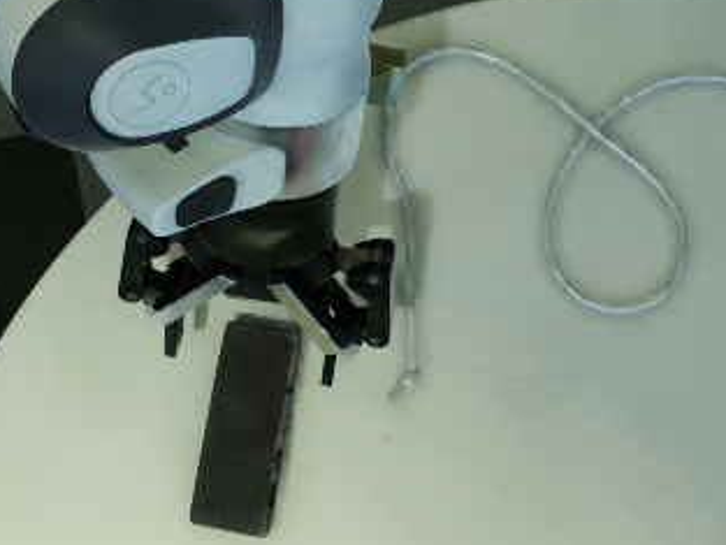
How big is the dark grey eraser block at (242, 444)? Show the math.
Real size ≈ 12.6 cm
Endpoints: (228, 530), (264, 325)
Size in pixels = √((264 - 228)² + (530 - 325)²) = 208 px
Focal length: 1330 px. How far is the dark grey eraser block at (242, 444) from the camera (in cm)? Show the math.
Depth = focal length · real size / size in pixels = 1330 · 12.6 / 208 = 80.6 cm
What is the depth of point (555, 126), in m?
0.856
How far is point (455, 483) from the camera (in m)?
0.814
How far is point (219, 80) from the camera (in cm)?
52.9
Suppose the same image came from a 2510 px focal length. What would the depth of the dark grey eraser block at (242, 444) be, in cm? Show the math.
Depth = focal length · real size / size in pixels = 2510 · 12.6 / 208 = 152.0 cm
